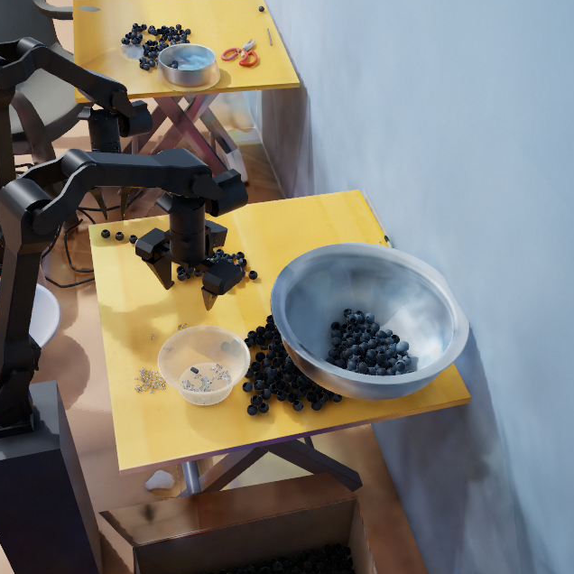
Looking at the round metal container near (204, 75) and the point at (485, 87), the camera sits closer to the point at (485, 87).
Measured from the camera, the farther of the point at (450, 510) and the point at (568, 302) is the point at (450, 510).
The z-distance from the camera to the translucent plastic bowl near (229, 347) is one hundred twenty-seven centimetres.
